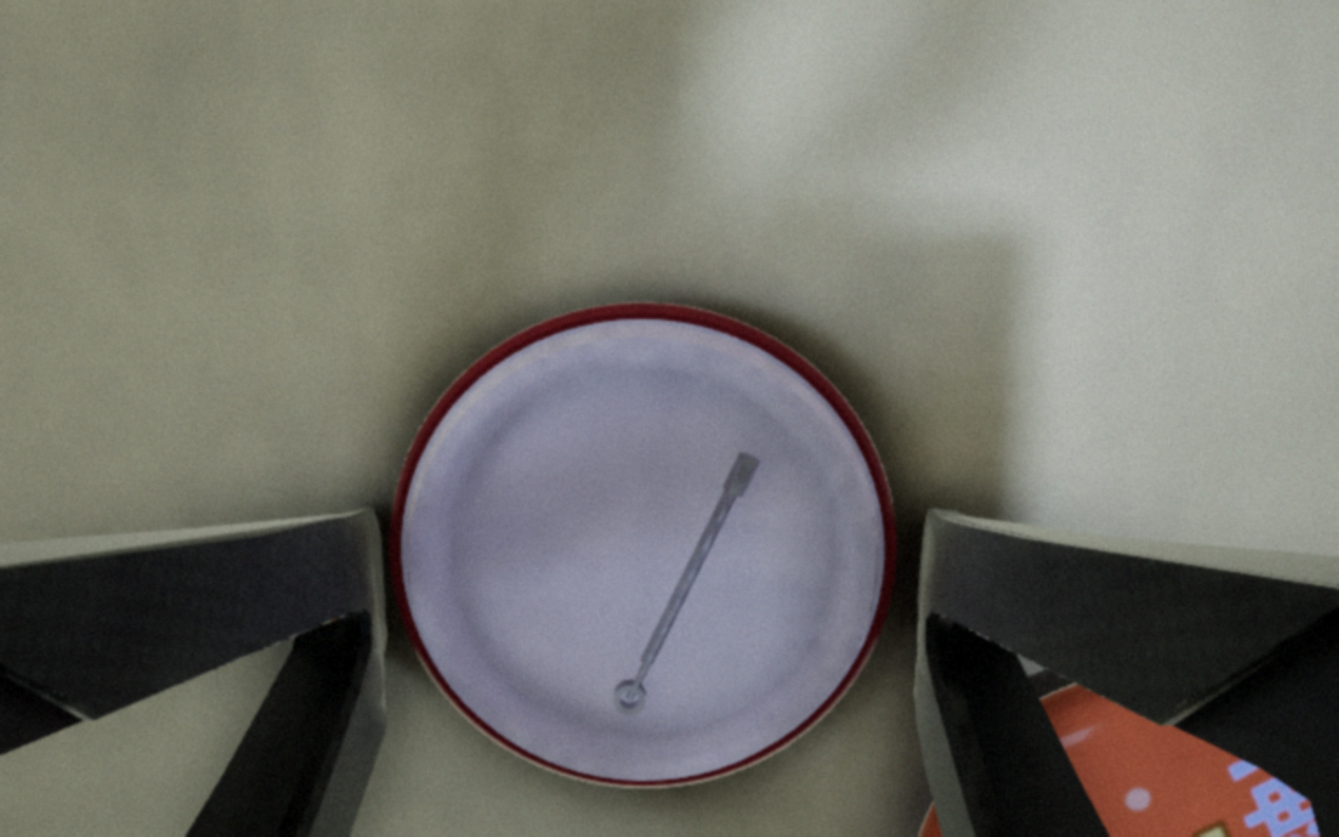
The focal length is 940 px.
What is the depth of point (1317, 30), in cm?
8.9
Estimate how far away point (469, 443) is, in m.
0.09
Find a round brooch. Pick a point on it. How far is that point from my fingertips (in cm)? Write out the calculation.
Where the fingertips would meet: pixel (644, 571), depth ~ 9.8 cm
Round brooch: pixel (616, 527), depth ~ 9.3 cm
Ahead = object depth - fingertip depth = 9.3 - 9.8 = -0.5 cm
Right of the fingertips ~ -0.3 cm
Down from the fingertips ~ -0.5 cm
Straight-line distance = sqrt(ahead**2 + right**2 + down**2) = sqrt((-0.5)**2 + (-0.3)**2 + (-0.5)**2) = 0.8 cm
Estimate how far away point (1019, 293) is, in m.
0.09
